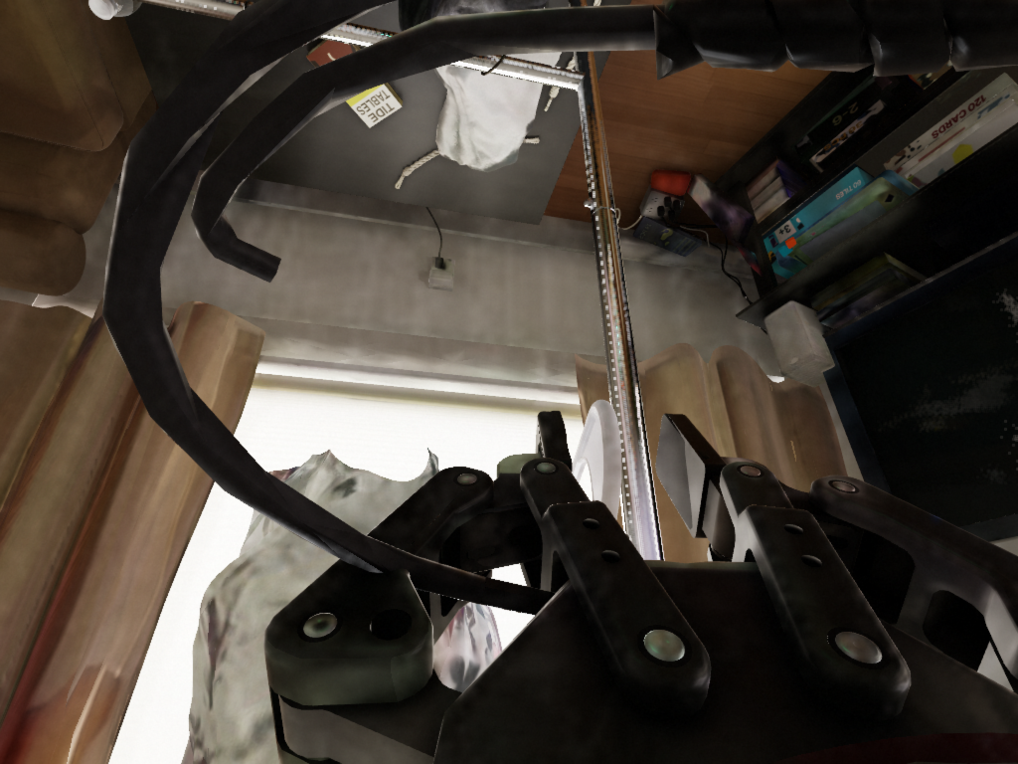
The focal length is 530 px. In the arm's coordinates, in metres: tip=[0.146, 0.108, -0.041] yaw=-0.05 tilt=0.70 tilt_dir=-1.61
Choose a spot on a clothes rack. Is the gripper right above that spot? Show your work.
Clothes rack: pixel (637, 526)
Going straight down, the gripper lands at: (605, 422)
Offset right in the image: about 0.062 m
Offset up in the image: about -0.202 m
Image right, in the arm's axes = (cos(yaw), sin(yaw)) = (cos(-0.05), sin(-0.05)) = (0.999, -0.050)
Image up, in the arm's axes = (-sin(yaw), cos(yaw)) = (0.050, 0.999)
Move = offset right * image right + offset up * image up = 0.062 * (0.999, -0.050) + (-0.202) * (0.050, 0.999) = (0.052, -0.205) m
New position = tip + move = (0.146, 0.108) + (0.052, -0.205) = (0.198, -0.097) m
Distance to move = sqrt(0.052^2 + (-0.205)^2) = 0.211 m
Lined up (within 0.02 m)? 0.211 >= 0.02, so no
